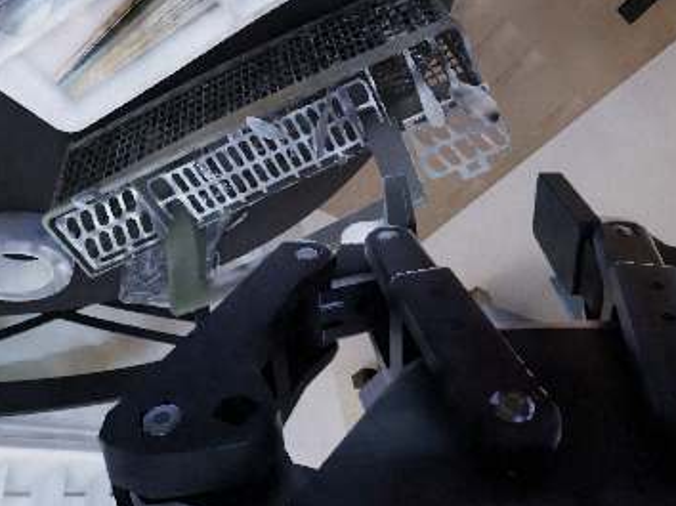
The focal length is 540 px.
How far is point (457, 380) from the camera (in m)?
0.076
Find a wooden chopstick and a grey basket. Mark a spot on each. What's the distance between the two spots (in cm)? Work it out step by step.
Wooden chopstick: at (125, 4), depth ≈ 52.4 cm
Grey basket: at (184, 230), depth ≈ 54.8 cm
Gap across the image ≈ 22.6 cm
Depth gap = 54.8 - 52.4 = 2.4 cm
Distance = sqrt(gap across the image^2 + depth gap^2) = sqrt(22.6^2 + 2.4^2) = 22.7 cm
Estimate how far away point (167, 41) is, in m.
0.566
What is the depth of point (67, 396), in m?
0.809
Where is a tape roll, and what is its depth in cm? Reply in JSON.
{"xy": [27, 275], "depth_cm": 71.4}
